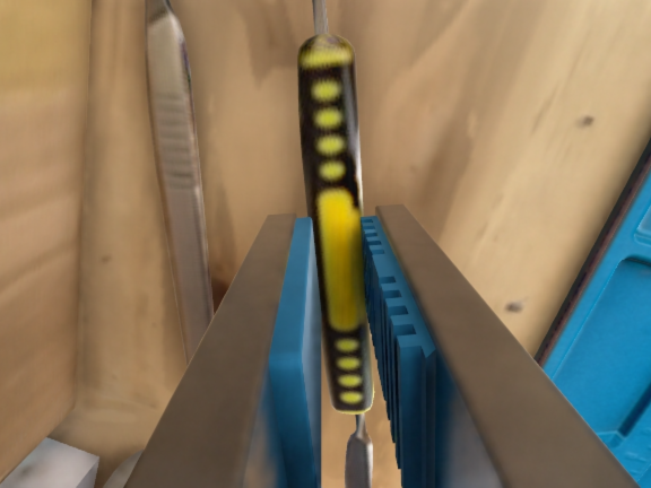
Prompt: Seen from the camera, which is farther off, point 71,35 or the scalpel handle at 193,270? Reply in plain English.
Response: Of point 71,35 and the scalpel handle at 193,270, the more remote from the camera is the scalpel handle at 193,270.

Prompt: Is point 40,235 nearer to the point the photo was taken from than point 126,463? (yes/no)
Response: yes

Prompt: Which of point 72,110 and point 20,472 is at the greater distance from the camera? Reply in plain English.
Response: Seen from the camera, of point 72,110 and point 20,472 the further one is point 20,472.

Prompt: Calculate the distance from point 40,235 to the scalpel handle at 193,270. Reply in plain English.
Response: Measured in 3D, the distance from point 40,235 to the scalpel handle at 193,270 is 37 mm.

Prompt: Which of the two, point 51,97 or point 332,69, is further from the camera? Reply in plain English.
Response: Checking point 51,97 against point 332,69, the farther from the camera turns out to be point 51,97.

